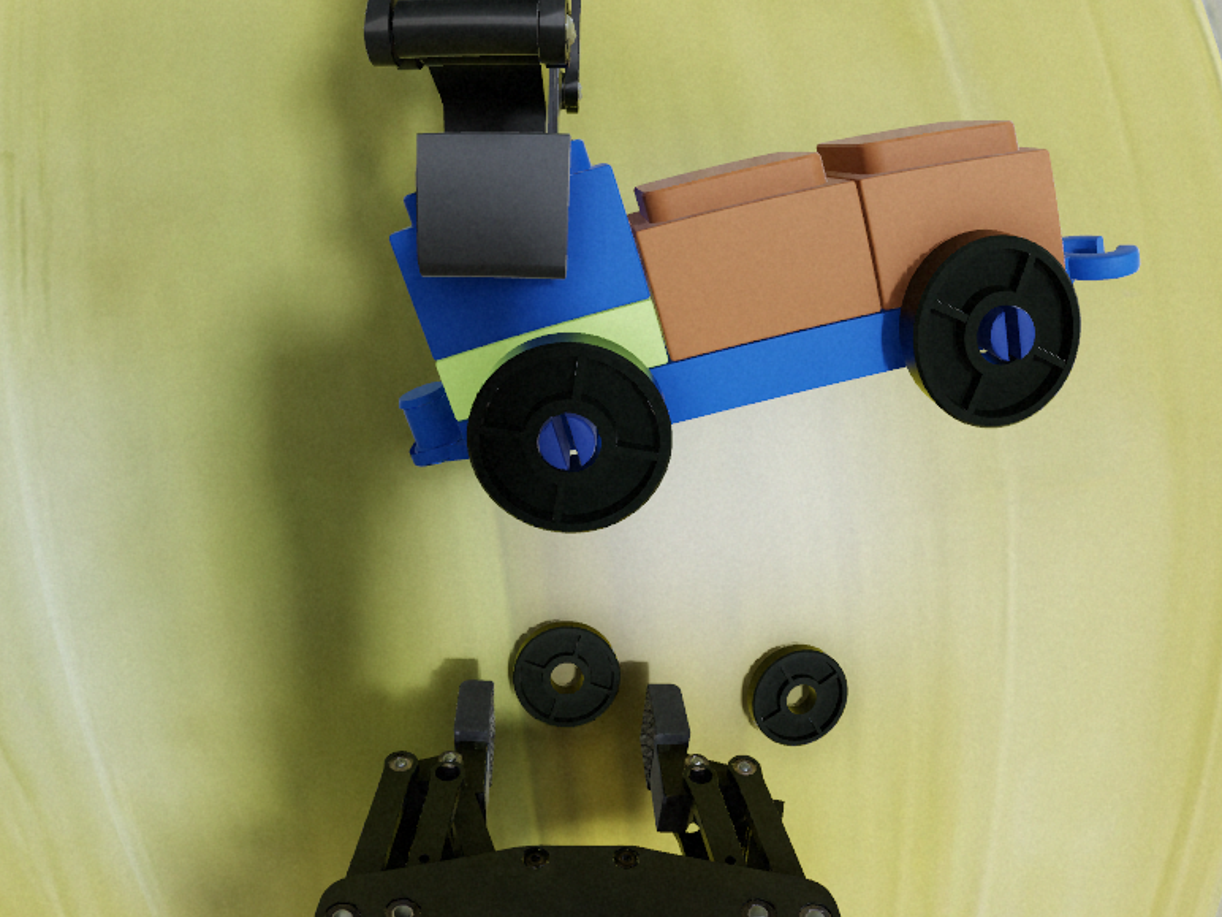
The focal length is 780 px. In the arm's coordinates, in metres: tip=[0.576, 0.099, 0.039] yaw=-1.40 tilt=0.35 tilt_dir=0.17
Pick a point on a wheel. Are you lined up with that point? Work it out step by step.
Wheel: at (535, 696)
Spot straight below the gripper: (567, 700)
Offset right in the image ≈ -0.008 m
Offset up in the image ≈ 0.001 m
Image right, in the arm's axes = (cos(yaw), sin(yaw)) = (cos(-1.40), sin(-1.40)) = (0.170, -0.985)
Image up, in the arm's axes = (-sin(yaw), cos(yaw)) = (0.985, 0.170)
Move = offset right × image right + offset up × image up = -0.008 × (0.170, -0.985) + 0.001 × (0.985, 0.170) = (0.000, 0.008) m
Target = tip + move = (0.576, 0.099) + (0.000, 0.008) = (0.576, 0.107) m
Distance to move = √(0.000² + 0.008²) = 0.008 m
Lined up (within 0.02 m)? 0.008 < 0.02, so yes
